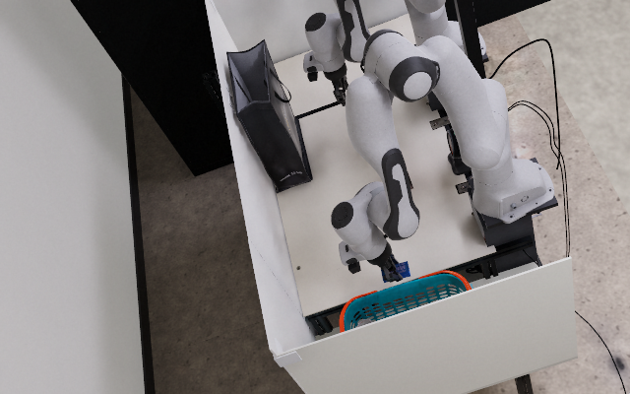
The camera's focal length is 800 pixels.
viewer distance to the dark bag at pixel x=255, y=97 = 2.7 metres
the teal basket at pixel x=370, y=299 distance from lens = 2.3 metres
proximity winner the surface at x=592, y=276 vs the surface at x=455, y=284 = the surface at x=455, y=284
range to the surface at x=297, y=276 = 2.5 metres
